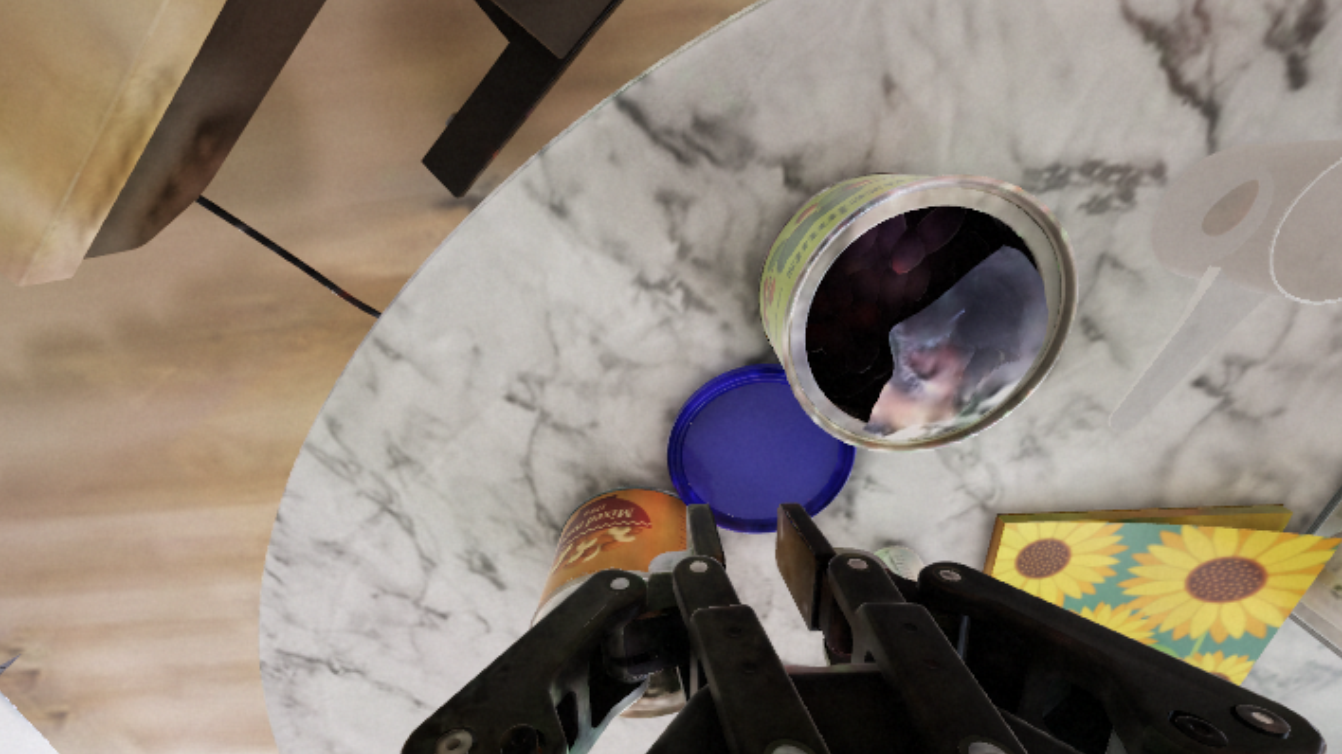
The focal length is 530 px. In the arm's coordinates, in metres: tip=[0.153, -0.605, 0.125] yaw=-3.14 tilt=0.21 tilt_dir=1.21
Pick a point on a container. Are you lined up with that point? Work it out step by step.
Container: at (891, 305)
Going straight down, the gripper lands at: (723, 423)
Offset right in the picture: about 0.052 m
Offset up in the picture: about 0.060 m
Picture right, in the arm's axes = (cos(yaw), sin(yaw)) = (cos(-3.14), sin(-3.14)) = (-1.000, -0.002)
Picture up, in the arm's axes = (-sin(yaw), cos(yaw)) = (0.002, -1.000)
Move = offset right * picture right + offset up * picture up = 0.052 * (-1.000, -0.002) + 0.060 * (0.002, -1.000) = (-0.052, -0.060) m
Goal = tip + move = (0.153, -0.605) + (-0.052, -0.060) = (0.101, -0.665) m
Length of the move = sqrt((-0.052)^2 + (-0.060)^2) = 0.079 m
Lined up (within 0.02 m)? 0.079 >= 0.02, so no
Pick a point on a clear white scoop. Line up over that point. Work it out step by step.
Clear white scoop: at (1322, 199)
Going straight down, the gripper lands at: (723, 423)
Offset right in the picture: about 0.196 m
Offset up in the picture: about 0.092 m
Picture right, in the arm's axes = (cos(yaw), sin(yaw)) = (cos(-3.14), sin(-3.14)) = (-1.000, -0.002)
Picture up, in the arm's axes = (-sin(yaw), cos(yaw)) = (0.002, -1.000)
Move = offset right * picture right + offset up * picture up = 0.196 * (-1.000, -0.002) + 0.092 * (0.002, -1.000) = (-0.196, -0.092) m
Goal = tip + move = (0.153, -0.605) + (-0.196, -0.092) = (-0.043, -0.697) m
Length of the move = sqrt((-0.196)^2 + (-0.092)^2) = 0.217 m
Already lined up (within 0.02 m)? 0.217 >= 0.02, so no
